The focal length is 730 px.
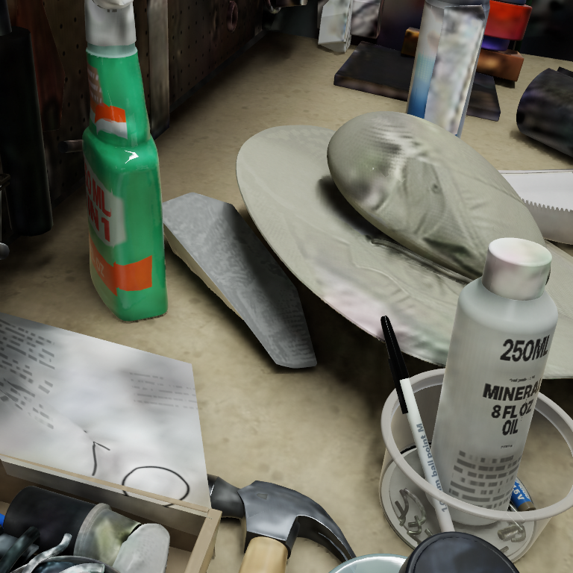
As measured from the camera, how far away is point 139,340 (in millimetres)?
570

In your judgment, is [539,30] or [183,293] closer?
[183,293]

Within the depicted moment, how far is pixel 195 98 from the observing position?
39.06 inches

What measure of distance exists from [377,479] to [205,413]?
0.415ft

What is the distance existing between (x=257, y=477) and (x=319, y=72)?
0.79 m

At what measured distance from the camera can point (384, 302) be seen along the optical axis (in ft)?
1.62

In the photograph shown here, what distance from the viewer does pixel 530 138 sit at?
3.172 feet

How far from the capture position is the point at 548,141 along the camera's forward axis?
3.011ft

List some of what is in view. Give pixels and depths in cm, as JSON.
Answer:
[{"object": "grey wedge", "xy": [190, 218], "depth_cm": 64.6}, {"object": "white bottle", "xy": [471, 453], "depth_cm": 41.2}, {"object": "green spray bottle", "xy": [112, 254], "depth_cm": 56.1}, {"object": "white leaflet", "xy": [69, 388], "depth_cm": 49.1}]

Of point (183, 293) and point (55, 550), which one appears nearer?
point (55, 550)

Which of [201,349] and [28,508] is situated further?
[201,349]

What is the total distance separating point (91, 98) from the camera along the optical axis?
0.53 metres

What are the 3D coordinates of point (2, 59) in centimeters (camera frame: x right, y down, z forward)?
(-20.0, -16.0, 51.5)

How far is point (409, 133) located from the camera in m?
0.57

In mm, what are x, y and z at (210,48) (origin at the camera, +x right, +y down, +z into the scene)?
(-110, -345, 1061)

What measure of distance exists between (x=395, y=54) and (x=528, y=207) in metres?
0.54

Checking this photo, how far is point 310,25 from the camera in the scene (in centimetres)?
124.6

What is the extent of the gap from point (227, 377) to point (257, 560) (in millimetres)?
171
